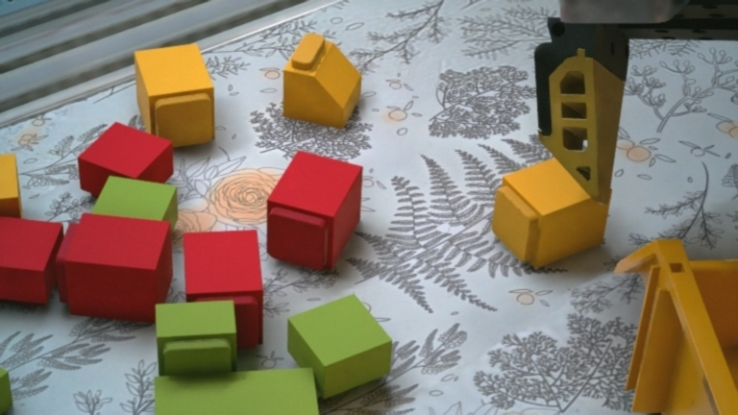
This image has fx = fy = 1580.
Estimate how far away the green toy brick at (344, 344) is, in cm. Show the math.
Real size ≈ 3.9 cm
Edges: (297, 363), (383, 329)
Size in pixels = √((383 − 297)² + (363 − 329)²) = 92 px
Distance = focal length × real size ÷ size in pixels = 1580 × 3.9 ÷ 92 = 67.0 cm
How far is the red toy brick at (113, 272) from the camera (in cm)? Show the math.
Real size ≈ 4.4 cm
Edges: (109, 318), (119, 216)
Size in pixels = √((119 − 109)² + (318 − 216)²) = 102 px
Distance = focal length × real size ÷ size in pixels = 1580 × 4.4 ÷ 102 = 68.2 cm
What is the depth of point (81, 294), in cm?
66.9
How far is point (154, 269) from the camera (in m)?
0.656
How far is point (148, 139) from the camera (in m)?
0.736
